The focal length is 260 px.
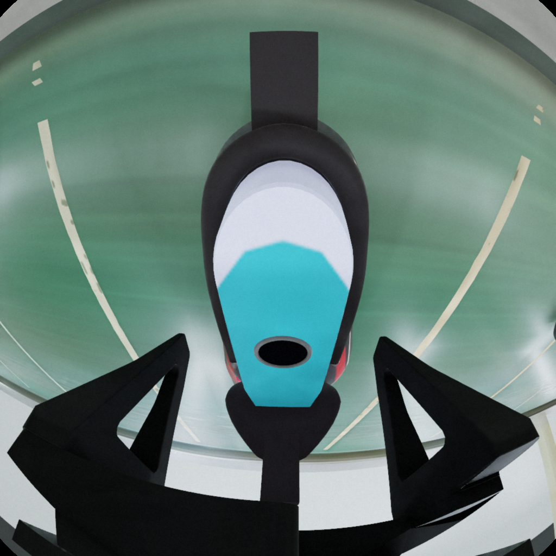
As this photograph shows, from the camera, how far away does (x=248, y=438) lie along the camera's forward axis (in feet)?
0.241

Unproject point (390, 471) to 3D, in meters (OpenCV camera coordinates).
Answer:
(0.045, 0.078, 0.079)

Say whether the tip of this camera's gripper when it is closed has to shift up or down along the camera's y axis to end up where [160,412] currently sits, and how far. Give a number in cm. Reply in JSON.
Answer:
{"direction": "down", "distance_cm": 2.4}

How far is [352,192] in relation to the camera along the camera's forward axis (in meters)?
0.053

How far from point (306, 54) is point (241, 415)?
4.04 inches

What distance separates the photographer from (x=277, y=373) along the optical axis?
6.6 cm

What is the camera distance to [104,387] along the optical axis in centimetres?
6.1

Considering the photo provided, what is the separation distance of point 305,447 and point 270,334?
4.6 centimetres

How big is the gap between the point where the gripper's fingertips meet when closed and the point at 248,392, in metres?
0.040

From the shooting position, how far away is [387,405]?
93mm

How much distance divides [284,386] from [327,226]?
0.052 metres

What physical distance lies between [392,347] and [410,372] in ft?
0.055

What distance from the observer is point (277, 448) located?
0.069 metres

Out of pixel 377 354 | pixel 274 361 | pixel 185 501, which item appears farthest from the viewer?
pixel 377 354

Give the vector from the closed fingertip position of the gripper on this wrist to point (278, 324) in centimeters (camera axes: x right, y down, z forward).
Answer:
(-0.1, -2.2, -6.2)

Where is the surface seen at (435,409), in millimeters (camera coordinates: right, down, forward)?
(46, 38, 61)

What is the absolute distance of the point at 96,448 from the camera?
4.7 cm

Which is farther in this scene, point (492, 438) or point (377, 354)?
point (377, 354)

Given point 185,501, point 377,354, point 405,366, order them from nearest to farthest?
1. point 185,501
2. point 405,366
3. point 377,354

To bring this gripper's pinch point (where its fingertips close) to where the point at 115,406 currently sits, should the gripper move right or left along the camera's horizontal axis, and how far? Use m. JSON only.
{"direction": "left", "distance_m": 0.047}

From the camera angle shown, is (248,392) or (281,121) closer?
(281,121)

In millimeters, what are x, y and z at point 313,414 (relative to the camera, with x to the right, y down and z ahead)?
(12, 47, 81)

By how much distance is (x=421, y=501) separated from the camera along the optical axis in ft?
0.176

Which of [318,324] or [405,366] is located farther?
[405,366]

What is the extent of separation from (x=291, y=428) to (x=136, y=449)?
6.6cm

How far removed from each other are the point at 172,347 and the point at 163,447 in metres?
0.043

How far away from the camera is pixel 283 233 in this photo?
38 mm
